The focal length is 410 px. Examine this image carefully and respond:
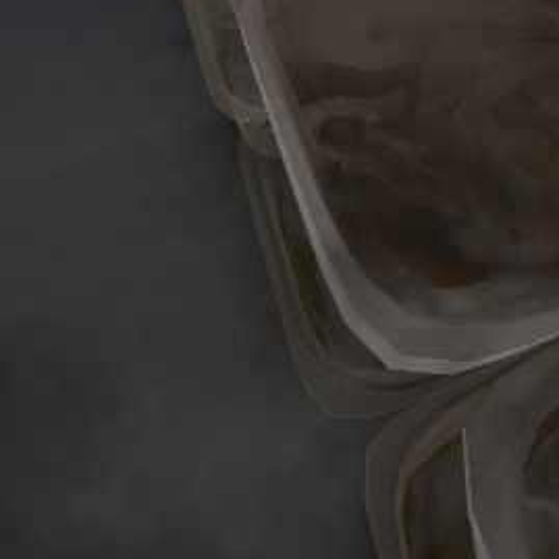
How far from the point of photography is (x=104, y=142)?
0.711ft

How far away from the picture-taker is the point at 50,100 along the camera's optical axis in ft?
0.736

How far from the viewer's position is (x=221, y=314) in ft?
0.619

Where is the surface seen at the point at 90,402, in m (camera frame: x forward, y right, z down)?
(0.177, -0.059, 0.033)

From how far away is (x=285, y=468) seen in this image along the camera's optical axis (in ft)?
0.560

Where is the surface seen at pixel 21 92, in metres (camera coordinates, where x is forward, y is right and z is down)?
(0.225, -0.125, -0.105)

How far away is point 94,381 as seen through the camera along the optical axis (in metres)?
0.179

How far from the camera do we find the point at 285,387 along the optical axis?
7.07 inches

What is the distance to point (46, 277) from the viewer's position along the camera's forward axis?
0.192m

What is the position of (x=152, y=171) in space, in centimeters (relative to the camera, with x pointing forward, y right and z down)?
(21.2, -5.6, -6.1)

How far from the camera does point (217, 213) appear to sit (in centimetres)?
20.5

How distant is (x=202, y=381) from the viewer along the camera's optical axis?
180 millimetres
